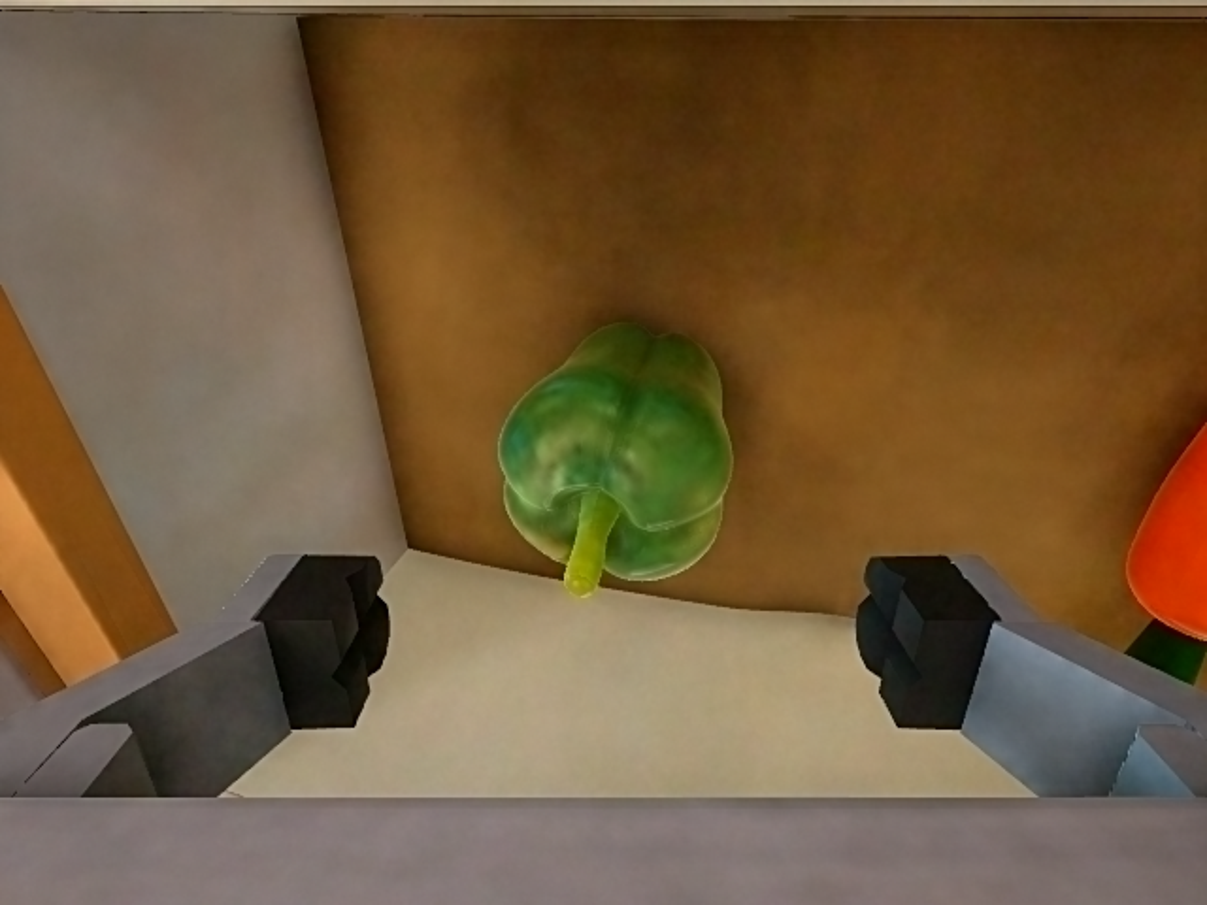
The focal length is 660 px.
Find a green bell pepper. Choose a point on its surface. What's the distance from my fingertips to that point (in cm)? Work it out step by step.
Where the fingertips would meet: pixel (622, 588), depth ≈ 10.0 cm
Green bell pepper: pixel (595, 453), depth ≈ 12.1 cm
Forward = object depth - fingertip depth = 12.1 - 10.0 = 2.1 cm
Right of the fingertips ≈ -0.4 cm
Down from the fingertips ≈ -2.0 cm
Straight-line distance = √(forward² + right² + down²) = √(2.1² + (-0.4)² + (-2.0)²) = 2.9 cm
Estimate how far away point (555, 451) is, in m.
0.12
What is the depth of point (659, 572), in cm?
13.3
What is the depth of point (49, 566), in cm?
11.3
